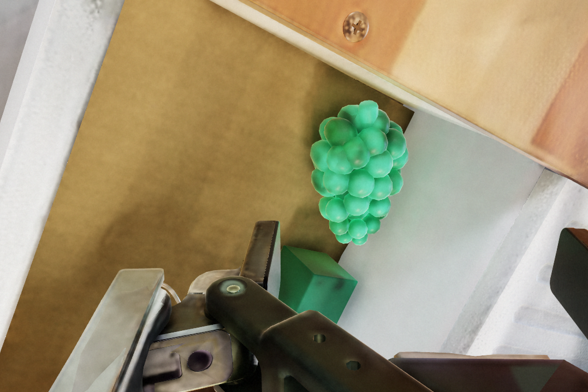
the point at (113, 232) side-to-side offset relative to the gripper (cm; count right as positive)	-11.3
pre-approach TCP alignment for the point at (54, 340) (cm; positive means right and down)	-14.2, 6.2
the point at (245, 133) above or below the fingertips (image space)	above
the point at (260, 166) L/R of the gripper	left
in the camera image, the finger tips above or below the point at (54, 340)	above
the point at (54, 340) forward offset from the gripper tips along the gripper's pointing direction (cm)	2.5
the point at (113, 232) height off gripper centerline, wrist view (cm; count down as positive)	1.7
